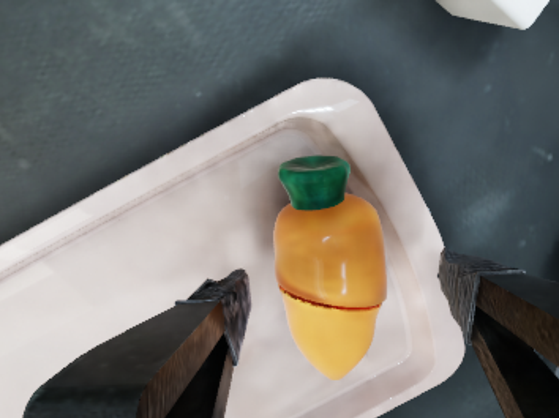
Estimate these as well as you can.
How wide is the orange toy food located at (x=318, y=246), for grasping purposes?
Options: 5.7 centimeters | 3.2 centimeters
3.2 centimeters

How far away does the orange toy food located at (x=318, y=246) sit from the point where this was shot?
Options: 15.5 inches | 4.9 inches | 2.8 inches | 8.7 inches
4.9 inches

